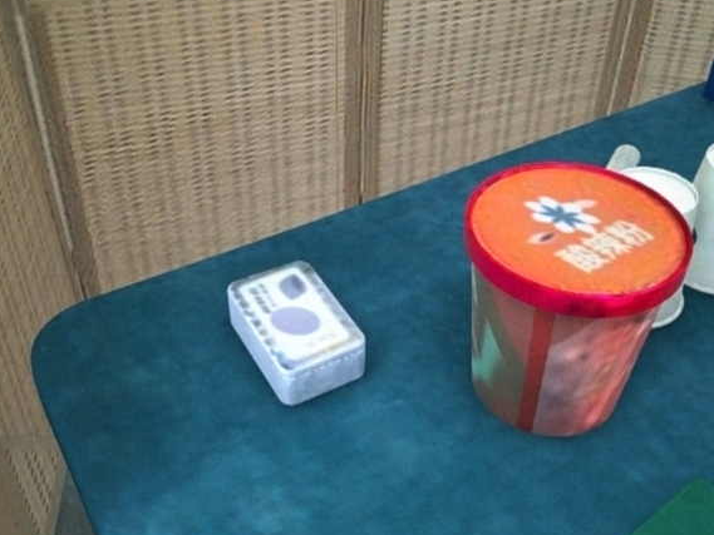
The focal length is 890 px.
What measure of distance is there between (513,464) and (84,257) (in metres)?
1.126

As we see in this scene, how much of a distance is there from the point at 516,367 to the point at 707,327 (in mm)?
177

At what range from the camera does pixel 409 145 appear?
60.46 inches

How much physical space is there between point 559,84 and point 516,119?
9.5cm

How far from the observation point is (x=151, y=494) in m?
0.479

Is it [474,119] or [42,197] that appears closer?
[42,197]

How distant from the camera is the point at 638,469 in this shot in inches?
19.52

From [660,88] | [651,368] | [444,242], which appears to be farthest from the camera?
[660,88]

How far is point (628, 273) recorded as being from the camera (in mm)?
441

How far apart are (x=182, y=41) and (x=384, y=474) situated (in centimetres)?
95.7

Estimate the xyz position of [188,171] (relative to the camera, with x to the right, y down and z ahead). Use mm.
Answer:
(-273, -157, 1434)

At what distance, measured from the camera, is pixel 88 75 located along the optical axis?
128.3cm

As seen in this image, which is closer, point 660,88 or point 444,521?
point 444,521

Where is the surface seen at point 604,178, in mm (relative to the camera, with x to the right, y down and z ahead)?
(141, -51, 505)

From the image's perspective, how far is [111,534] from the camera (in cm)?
46.0

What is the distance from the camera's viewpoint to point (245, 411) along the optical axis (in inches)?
20.64

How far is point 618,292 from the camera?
430 millimetres
